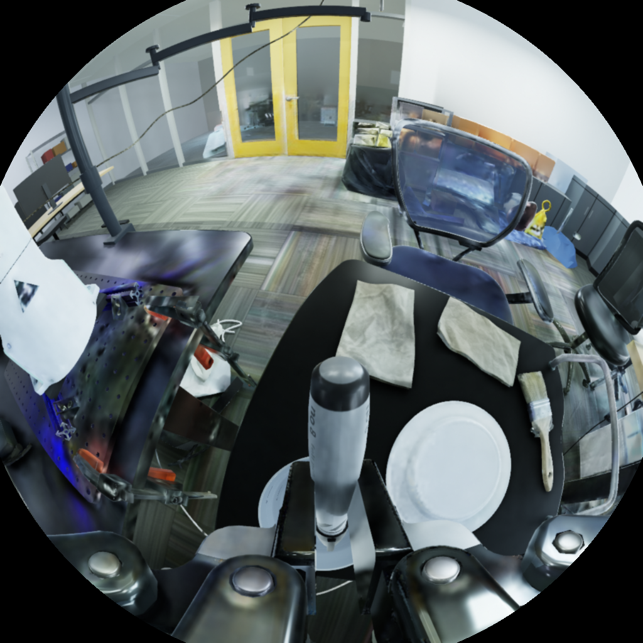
[request] Report the depth value at the marker @ 339,460. Don't use digits.
[reply] Four centimetres
[request] Find the depth of the paintbrush @ 537,414. Don't use digits.
[reply] Twenty-four centimetres
[request] need distance the surface at 79,405 to the paintbrush @ 537,414
Don't use digits.
[reply] Sixty-four centimetres
[request] Need the closer of the beige rectangular sheet @ 377,317 and the office chair @ 449,187 to the camera.
[reply] The beige rectangular sheet
[request] Which one is deeper in the image, the surface at 530,422 or the surface at 539,331?
[reply] The surface at 539,331
[request] Quick one: depth of the surface at 262,254? Don't use digits.
[reply] One hundred fifty-two centimetres
